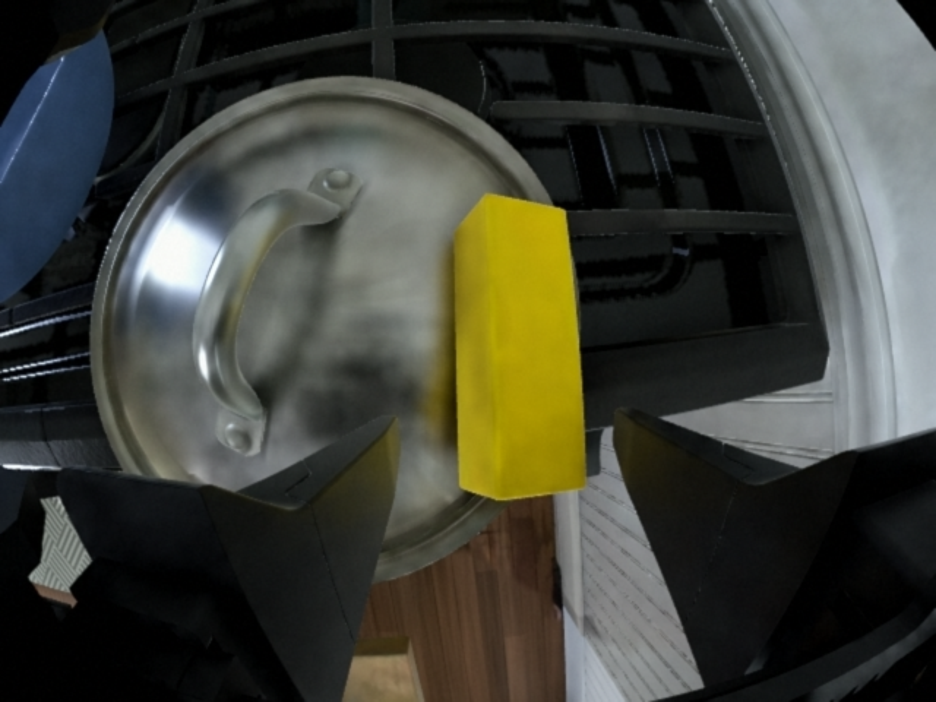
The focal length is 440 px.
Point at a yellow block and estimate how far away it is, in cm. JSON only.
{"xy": [530, 452], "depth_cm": 10.6}
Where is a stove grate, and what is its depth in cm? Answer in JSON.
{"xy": [729, 359], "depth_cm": 15.4}
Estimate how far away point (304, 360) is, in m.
0.128
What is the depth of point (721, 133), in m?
0.168
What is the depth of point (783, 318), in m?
0.168
